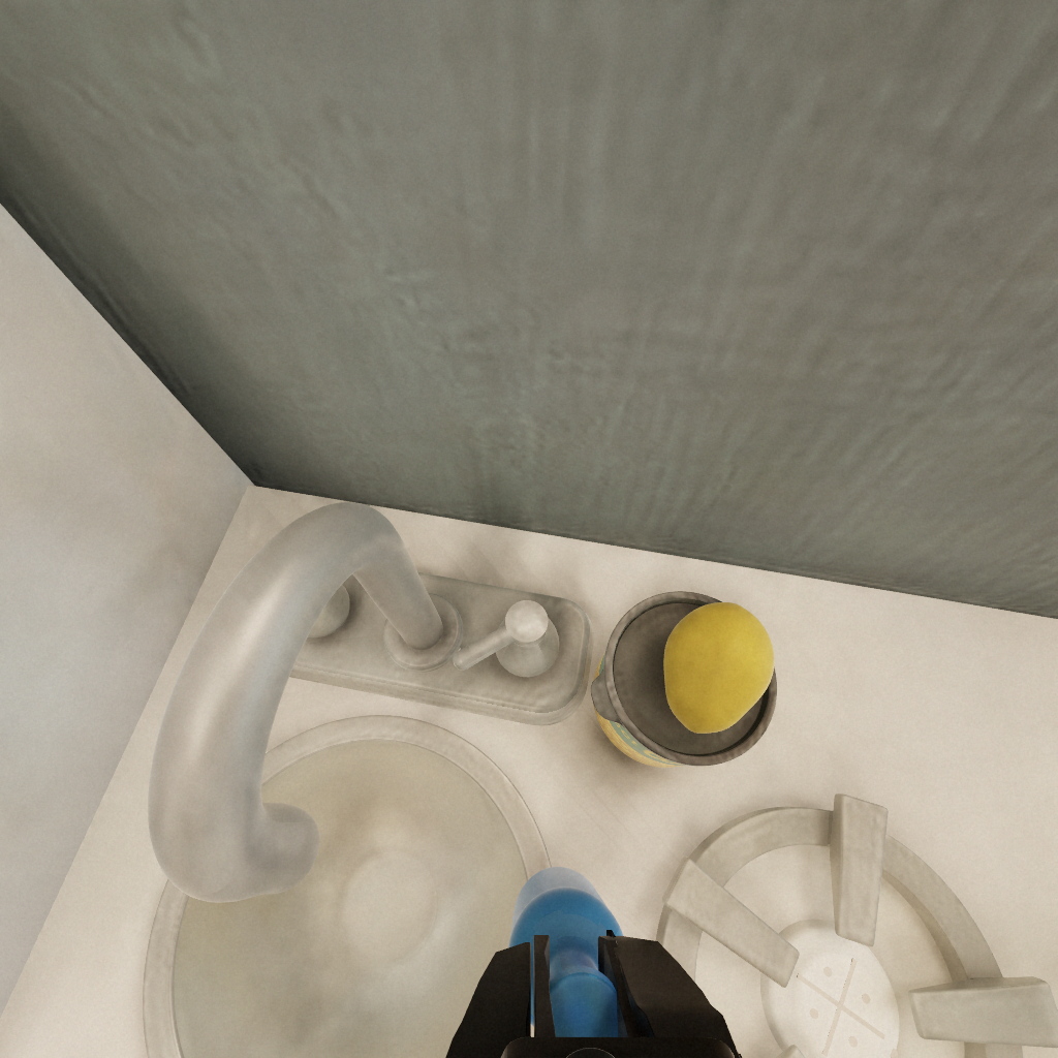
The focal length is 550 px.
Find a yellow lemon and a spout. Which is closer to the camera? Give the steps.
Yellow lemon: at (719, 683), depth ~ 17.5 cm
Spout: at (239, 707), depth ~ 10.2 cm
Compare the depths: 10.2 < 17.5
Closer: spout
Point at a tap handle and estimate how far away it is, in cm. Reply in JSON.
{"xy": [520, 643], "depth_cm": 21.8}
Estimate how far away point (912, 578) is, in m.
0.27
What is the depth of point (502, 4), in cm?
10.1
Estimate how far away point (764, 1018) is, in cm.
20.7
